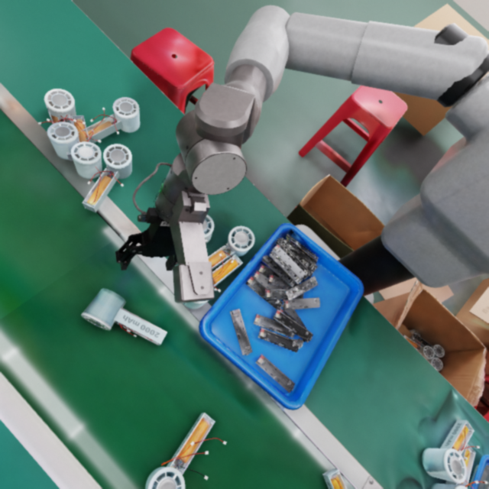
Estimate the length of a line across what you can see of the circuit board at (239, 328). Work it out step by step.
True size ≈ 9.4 cm
Edge pixels: (234, 310), (247, 355)
Apparent size = sqrt((247 - 234)^2 + (355 - 310)^2) = 47 px
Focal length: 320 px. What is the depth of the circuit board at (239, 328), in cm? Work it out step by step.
Depth = focal length * true size / apparent size = 320 * 9.4 / 47 = 64.0 cm
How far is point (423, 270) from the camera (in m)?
0.682
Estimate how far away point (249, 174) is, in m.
1.786
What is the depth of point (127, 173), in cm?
73.2
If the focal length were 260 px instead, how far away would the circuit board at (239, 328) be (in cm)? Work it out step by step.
Depth = focal length * true size / apparent size = 260 * 9.4 / 47 = 52.0 cm
